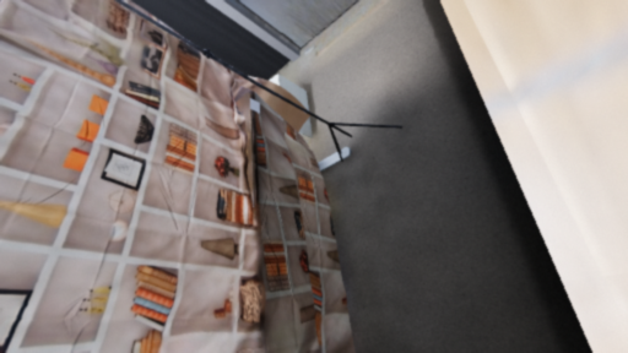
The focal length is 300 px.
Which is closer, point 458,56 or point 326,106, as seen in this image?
point 458,56

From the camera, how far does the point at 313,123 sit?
2.38m

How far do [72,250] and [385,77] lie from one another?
185.5cm

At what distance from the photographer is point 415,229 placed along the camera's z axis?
1.61m

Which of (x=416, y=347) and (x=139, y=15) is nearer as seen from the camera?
(x=139, y=15)

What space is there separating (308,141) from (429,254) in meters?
1.25

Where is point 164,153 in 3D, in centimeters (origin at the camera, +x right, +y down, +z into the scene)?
(-49.6, -7.6, 99.3)

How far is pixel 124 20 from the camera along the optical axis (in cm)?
109.0

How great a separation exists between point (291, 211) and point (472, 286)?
89.6 cm

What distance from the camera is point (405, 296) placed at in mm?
1558

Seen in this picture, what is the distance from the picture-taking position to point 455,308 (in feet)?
4.55

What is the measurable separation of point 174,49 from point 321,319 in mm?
1250

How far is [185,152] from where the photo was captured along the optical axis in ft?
3.48

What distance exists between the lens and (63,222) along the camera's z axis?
0.71m

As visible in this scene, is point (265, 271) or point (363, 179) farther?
point (363, 179)

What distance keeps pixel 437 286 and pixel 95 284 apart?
4.541ft

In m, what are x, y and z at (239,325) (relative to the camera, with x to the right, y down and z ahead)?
(-0.232, 0.466, 0.932)

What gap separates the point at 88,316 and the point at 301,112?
138.6 centimetres

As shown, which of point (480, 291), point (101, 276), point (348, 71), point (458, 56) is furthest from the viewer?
point (348, 71)

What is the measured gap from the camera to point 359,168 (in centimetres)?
195.6

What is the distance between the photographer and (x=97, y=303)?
692 millimetres

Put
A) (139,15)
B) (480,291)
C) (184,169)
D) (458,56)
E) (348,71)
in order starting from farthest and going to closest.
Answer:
(348,71), (458,56), (480,291), (139,15), (184,169)

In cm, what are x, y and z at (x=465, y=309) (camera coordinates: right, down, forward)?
(69.0, 60.6, 135.9)
